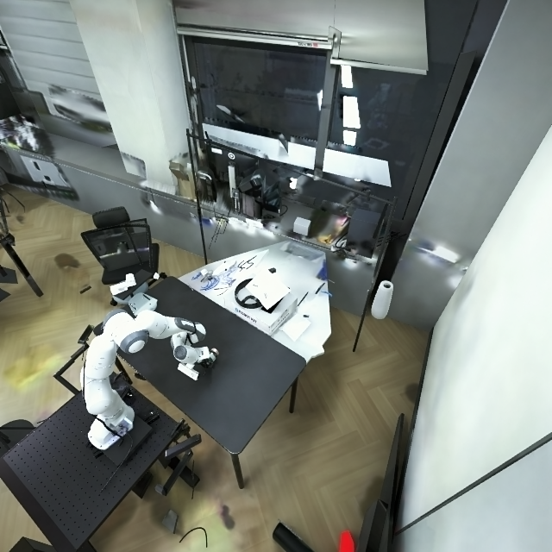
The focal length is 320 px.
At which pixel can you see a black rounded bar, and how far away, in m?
(280,532), 1.892 m

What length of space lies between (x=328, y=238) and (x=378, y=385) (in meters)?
1.316

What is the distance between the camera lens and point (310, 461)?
88.80 inches

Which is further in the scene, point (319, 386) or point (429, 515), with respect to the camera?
point (319, 386)

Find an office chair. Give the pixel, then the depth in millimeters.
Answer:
(119, 260), 2885 millimeters

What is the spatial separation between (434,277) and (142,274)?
2.427 m

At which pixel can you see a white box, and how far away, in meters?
(266, 325), 2.114 meters

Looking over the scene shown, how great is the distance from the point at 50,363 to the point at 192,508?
69.24 inches

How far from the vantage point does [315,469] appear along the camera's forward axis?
222.1 centimetres

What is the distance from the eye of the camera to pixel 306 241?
2931 mm

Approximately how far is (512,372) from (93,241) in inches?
113.84

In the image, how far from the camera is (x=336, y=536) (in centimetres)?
195.7

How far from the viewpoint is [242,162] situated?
3.099m

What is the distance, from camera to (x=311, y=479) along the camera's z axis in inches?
85.63

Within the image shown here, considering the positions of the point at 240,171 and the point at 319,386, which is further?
the point at 240,171

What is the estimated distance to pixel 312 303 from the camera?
7.836 feet

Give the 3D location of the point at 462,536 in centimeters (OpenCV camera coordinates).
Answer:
(63.8, 89.1, 109.2)

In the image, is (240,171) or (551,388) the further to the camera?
(240,171)

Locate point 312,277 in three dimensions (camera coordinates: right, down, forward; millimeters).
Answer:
(297, 10, 2592)

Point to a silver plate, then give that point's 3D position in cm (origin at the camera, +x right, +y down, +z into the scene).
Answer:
(139,303), at (-98.4, 19.6, 230.2)

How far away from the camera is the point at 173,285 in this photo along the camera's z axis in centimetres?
246.8
